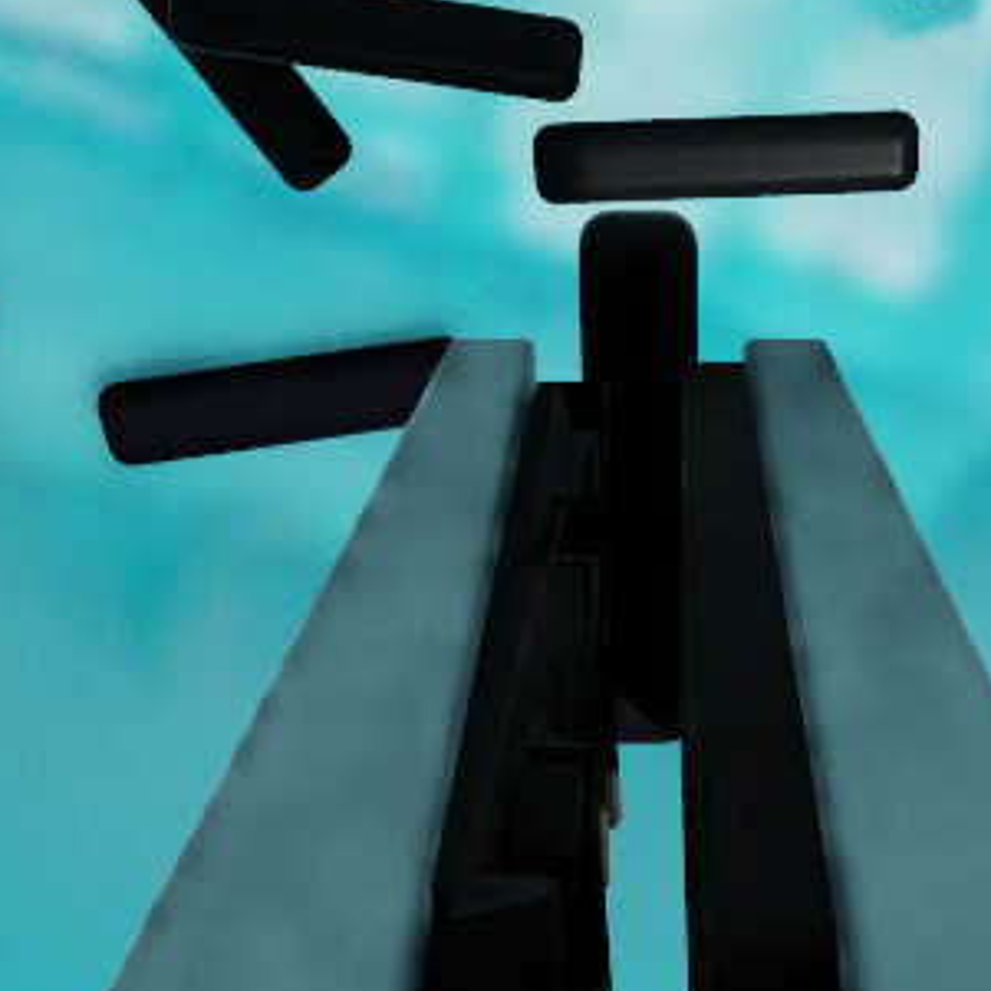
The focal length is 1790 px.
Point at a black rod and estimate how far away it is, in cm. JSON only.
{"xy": [488, 41], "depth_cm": 11.5}
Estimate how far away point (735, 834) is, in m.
0.046
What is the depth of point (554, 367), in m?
0.130
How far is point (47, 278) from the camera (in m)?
0.126
